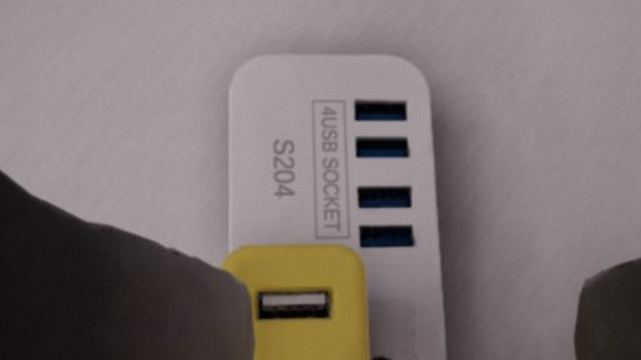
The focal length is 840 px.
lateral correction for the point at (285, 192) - Left.
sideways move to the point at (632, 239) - Right by 6.9 centimetres.
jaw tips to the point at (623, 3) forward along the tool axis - 17.1 centimetres.
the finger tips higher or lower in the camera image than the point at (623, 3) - Lower.
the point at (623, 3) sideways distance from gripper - Right by 7.2 centimetres.
